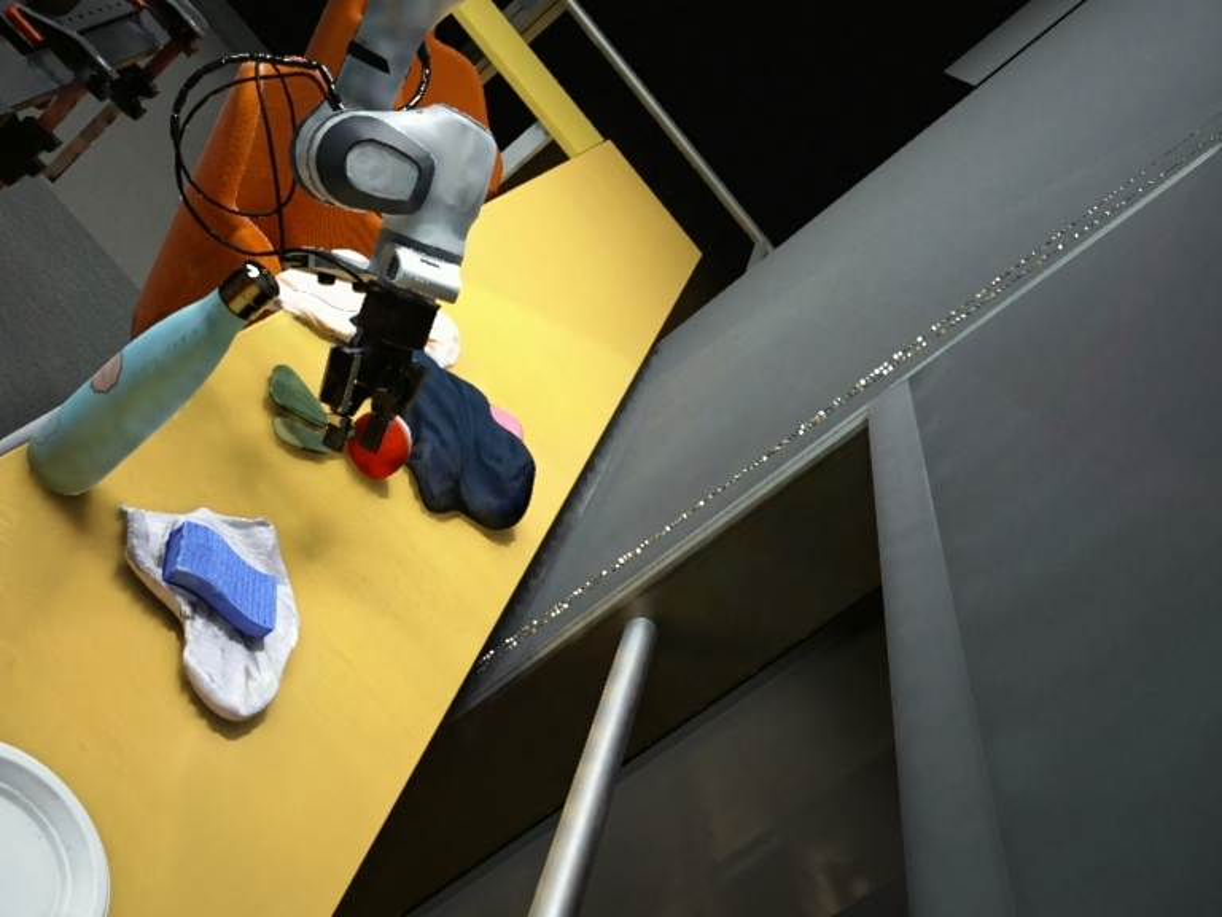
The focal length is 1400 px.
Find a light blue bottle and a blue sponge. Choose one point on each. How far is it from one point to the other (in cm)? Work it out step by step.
Light blue bottle: pixel (116, 403), depth ≈ 114.0 cm
Blue sponge: pixel (250, 608), depth ≈ 122.9 cm
Offset across the image ≈ 19.6 cm
Depth offset = 122.9 − 114.0 = 8.9 cm
Total distance = √(offset across the image² + depth offset²) = √(19.6² + 8.9²) = 21.5 cm
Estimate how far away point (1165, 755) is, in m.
0.610
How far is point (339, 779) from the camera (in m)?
1.255
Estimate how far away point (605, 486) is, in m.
2.314
